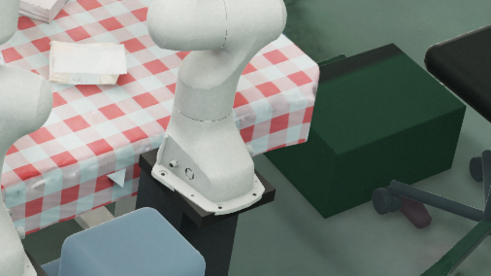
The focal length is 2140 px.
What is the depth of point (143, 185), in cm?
406.4
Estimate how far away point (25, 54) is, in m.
4.25
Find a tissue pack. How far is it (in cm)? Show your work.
Position in the image: (78, 56)
Endpoints: (55, 61), (126, 59)
Apparent span = sqrt((126 - 55)**2 + (61 - 59)**2) = 71 px
Actual span ~ 13.7 cm
Distance = focal length * actual span / apparent span = 2140 * 13.7 / 71 = 412.9 cm
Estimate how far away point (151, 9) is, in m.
3.79
